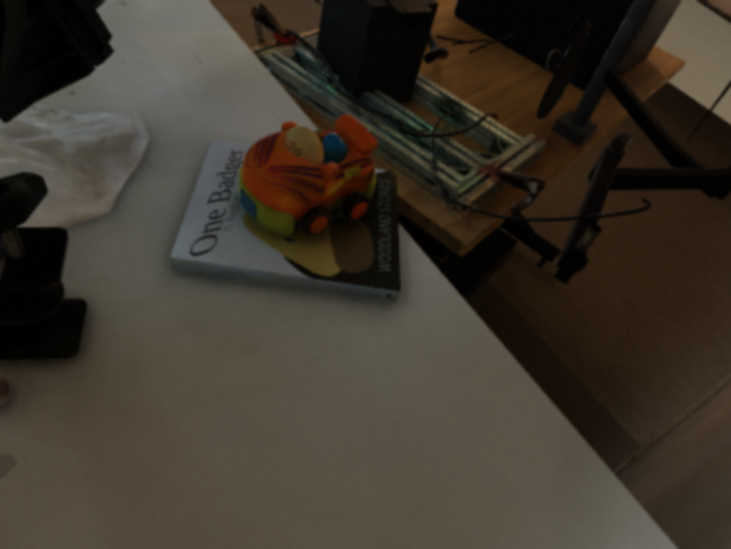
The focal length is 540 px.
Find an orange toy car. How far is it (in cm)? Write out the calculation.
Pixel: (328, 170)
Edges: (237, 186), (374, 169)
Size in pixels = sqrt((374 - 237)^2 + (186 - 169)^2) = 138 px
True size ≈ 11.8 cm
Depth = focal length * true size / size in pixels = 540 * 11.8 / 138 = 46.2 cm
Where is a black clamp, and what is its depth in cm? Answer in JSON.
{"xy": [31, 266], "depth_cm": 31.7}
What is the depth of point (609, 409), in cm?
180.3
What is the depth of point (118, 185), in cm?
46.9
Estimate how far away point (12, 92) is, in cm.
41.7
